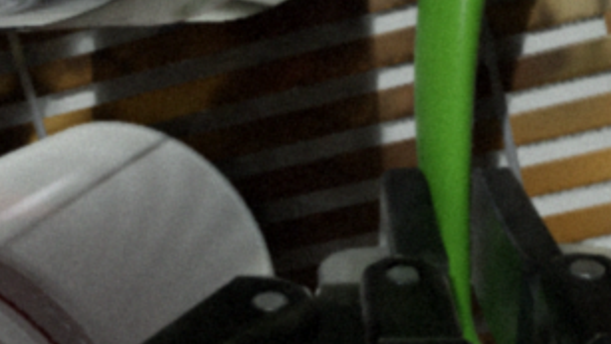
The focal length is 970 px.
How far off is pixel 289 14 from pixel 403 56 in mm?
27

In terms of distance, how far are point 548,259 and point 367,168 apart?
0.275 feet

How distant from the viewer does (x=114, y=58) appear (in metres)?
0.226

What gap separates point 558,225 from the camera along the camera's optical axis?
0.695 ft

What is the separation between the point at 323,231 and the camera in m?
0.223

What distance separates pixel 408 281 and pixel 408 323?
0.034 feet

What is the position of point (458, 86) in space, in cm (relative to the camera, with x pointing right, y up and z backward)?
(2.5, 1.4, -15.9)

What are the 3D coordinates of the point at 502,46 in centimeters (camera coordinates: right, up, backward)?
(4.3, 2.7, -21.0)

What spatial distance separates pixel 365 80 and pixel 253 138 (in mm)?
29

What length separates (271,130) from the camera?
0.726 ft

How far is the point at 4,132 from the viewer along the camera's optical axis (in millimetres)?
234

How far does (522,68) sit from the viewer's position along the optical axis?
208mm

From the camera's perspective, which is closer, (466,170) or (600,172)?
(466,170)

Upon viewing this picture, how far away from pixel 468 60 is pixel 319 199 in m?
0.074

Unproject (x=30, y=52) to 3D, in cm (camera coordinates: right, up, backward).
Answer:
(-6.5, 2.8, -23.3)

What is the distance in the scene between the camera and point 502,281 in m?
0.150

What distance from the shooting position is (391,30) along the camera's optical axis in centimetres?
21.3

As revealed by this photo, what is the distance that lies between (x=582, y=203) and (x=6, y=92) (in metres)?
0.136

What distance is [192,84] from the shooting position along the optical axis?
0.223 meters
